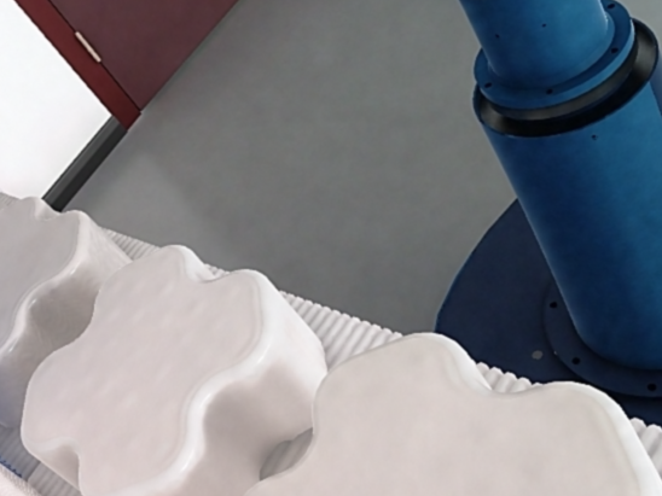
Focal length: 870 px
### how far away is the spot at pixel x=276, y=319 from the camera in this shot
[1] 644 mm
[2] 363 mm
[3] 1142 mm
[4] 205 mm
2

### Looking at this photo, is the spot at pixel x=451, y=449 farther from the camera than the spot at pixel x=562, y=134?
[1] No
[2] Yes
1

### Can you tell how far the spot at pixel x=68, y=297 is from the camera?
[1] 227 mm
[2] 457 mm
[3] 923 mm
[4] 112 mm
2

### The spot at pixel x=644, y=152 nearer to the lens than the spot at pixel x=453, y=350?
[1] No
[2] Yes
1

